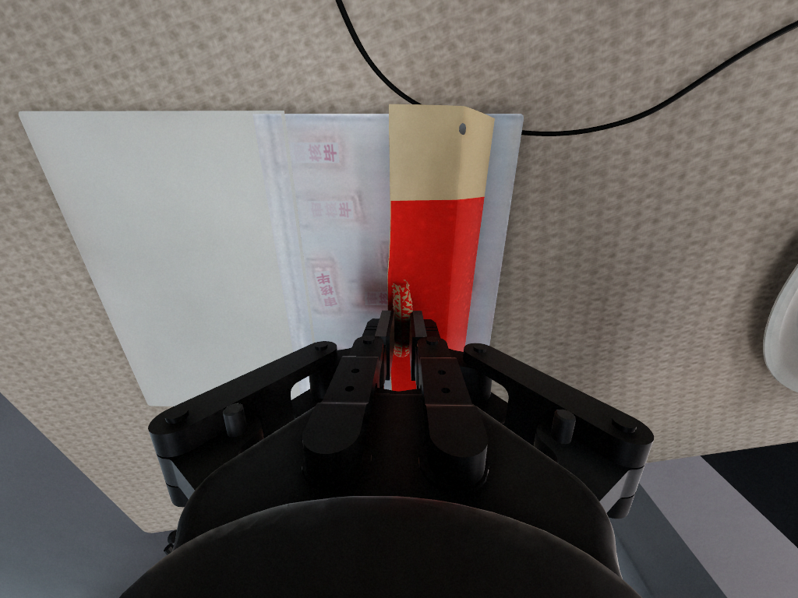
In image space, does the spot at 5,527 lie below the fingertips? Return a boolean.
True
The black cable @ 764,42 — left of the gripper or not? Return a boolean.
False
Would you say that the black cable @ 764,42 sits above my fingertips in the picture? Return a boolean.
True
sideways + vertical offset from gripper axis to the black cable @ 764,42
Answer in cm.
Right by 18.3 centimeters, up by 14.4 centimeters
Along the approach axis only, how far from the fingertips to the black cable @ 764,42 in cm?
3.9 centimeters
